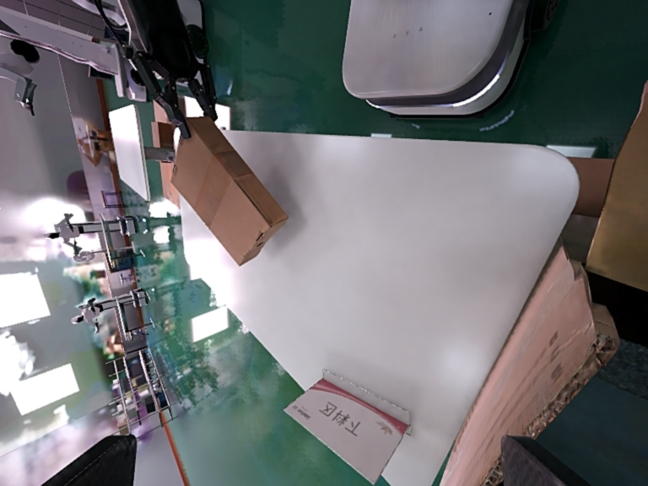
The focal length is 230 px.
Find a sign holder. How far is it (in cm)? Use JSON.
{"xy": [364, 420], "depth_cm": 39.2}
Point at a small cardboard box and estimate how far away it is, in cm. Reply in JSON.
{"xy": [200, 171], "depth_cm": 43.8}
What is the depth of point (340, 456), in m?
0.34
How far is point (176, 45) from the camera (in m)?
0.37
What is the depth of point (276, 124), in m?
1.46
